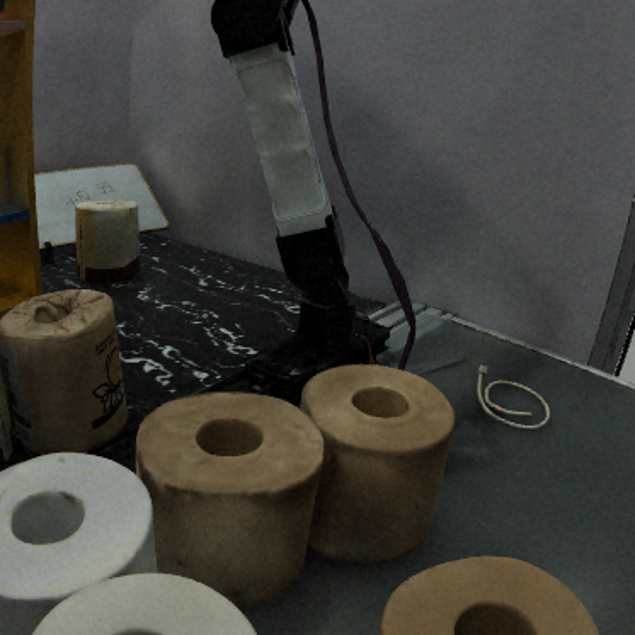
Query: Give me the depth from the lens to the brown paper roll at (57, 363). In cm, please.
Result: 41.0
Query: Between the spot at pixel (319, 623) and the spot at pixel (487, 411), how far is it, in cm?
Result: 33.2
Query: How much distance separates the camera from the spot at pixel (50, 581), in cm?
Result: 21.1
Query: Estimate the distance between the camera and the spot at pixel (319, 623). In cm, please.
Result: 31.6
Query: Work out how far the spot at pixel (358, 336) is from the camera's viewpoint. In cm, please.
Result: 66.3
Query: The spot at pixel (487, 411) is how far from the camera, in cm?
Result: 57.6
